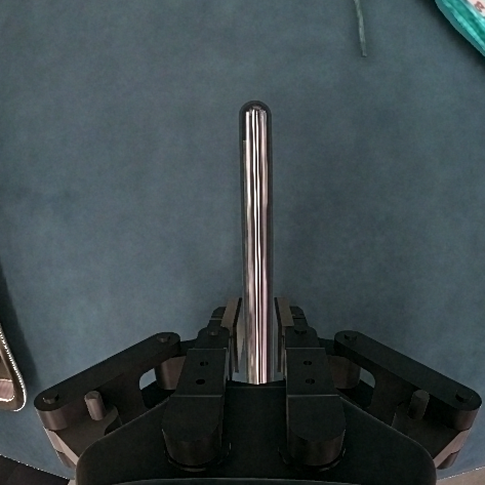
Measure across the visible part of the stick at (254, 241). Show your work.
True size: about 1.4 cm
Opposite edges: (241, 242), (273, 241)
Size in pixels = sqrt((273 - 241)^2 + (242 - 241)^2) = 32 px
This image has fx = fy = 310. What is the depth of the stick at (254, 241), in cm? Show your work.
Depth = focal length * true size / size in pixels = 310 * 1.4 / 32 = 13.6 cm
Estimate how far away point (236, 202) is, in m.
0.162
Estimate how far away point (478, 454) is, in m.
0.227
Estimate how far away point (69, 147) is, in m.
0.153
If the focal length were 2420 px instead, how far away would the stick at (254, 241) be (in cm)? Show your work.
Depth = focal length * true size / size in pixels = 2420 * 1.4 / 32 = 105.9 cm
